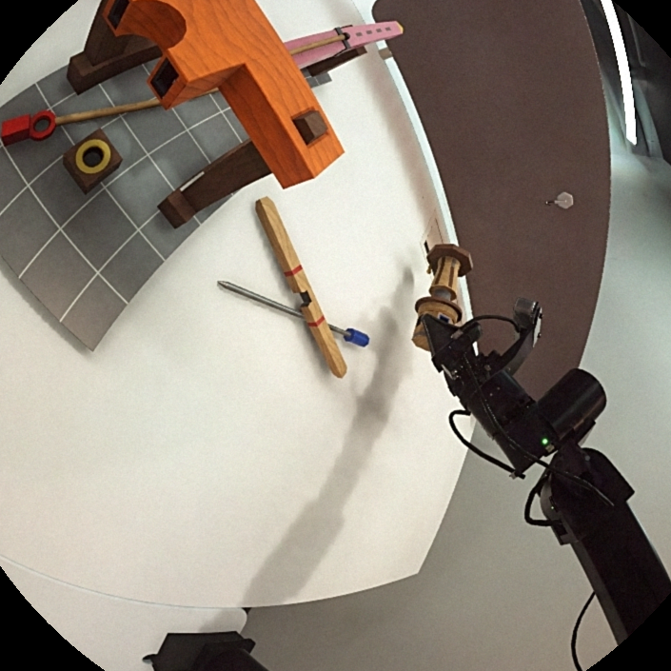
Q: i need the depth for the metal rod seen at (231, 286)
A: 0.185 metres
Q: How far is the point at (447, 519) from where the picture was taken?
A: 1.015 metres
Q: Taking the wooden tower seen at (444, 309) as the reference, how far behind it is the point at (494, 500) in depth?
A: 0.651 metres
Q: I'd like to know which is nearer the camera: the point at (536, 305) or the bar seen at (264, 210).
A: the bar seen at (264, 210)
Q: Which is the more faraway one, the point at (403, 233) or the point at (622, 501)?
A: the point at (403, 233)
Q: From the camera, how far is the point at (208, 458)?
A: 0.183 metres
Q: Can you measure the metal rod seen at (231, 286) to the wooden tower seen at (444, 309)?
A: 0.239 metres
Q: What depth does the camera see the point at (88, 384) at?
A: 0.118 metres
